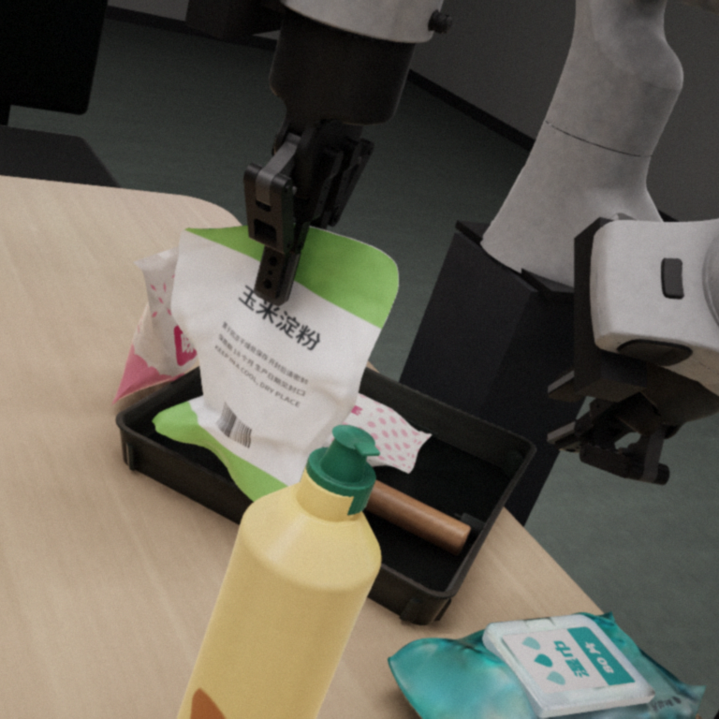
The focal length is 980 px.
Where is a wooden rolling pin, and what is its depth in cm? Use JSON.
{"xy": [382, 506], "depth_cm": 76.2}
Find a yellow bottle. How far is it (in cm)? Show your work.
Position in the image: (247, 653)
Endpoints: (221, 586), (352, 628)
Apparent size = sqrt((352 - 221)^2 + (628 - 586)^2) = 138 px
Physical size ≈ 5.9 cm
Distance from the camera = focal length * physical size / apparent size = 980 * 5.9 / 138 = 41.9 cm
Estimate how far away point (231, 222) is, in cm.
130.5
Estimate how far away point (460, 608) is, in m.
0.709
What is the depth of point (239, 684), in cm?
41.7
